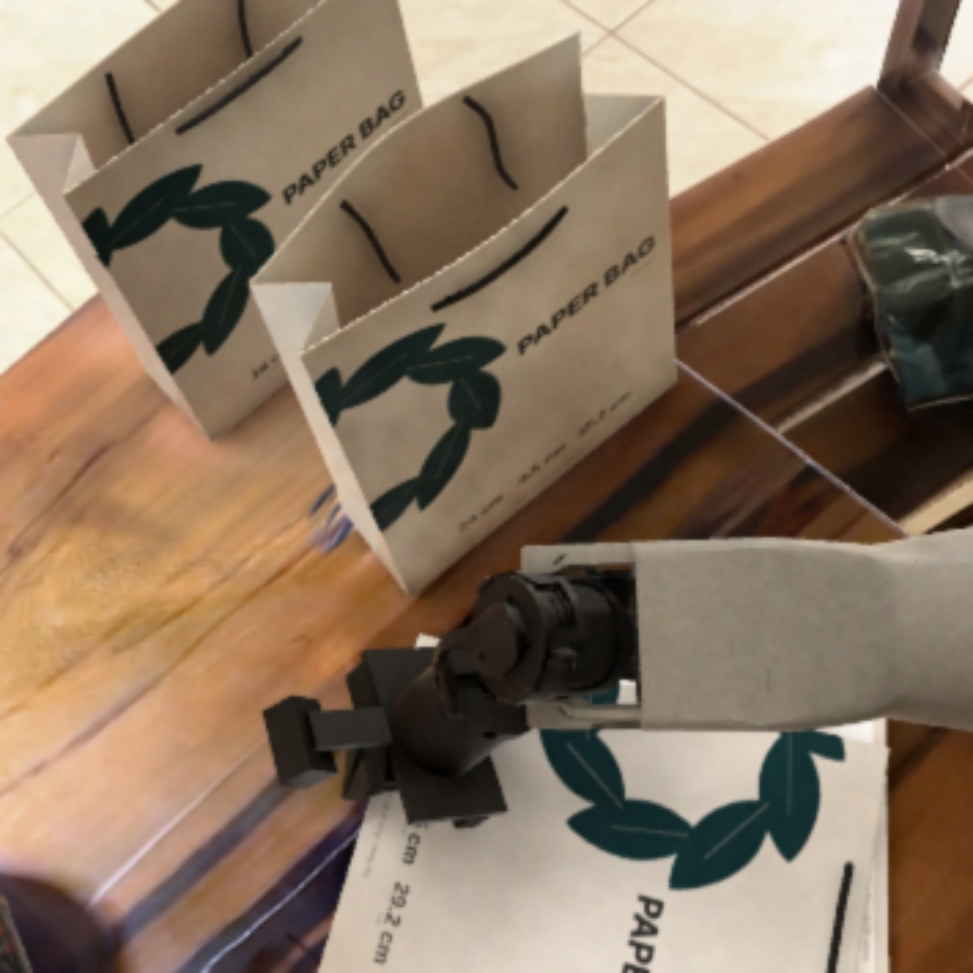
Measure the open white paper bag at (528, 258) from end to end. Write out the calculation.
Actual size ≈ 26.9 cm
Endpoints: (312, 435), (665, 148)
Size in pixels = √((665 - 312)² + (435 - 148)²) = 455 px
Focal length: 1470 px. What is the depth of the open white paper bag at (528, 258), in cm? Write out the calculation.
Depth = focal length × actual size / size in pixels = 1470 × 26.9 / 455 = 86.9 cm
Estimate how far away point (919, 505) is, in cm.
132.5
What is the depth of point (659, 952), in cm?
83.5
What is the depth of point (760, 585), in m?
0.705
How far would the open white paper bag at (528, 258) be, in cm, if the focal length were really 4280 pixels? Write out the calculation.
Depth = focal length × actual size / size in pixels = 4280 × 26.9 / 455 = 253.0 cm
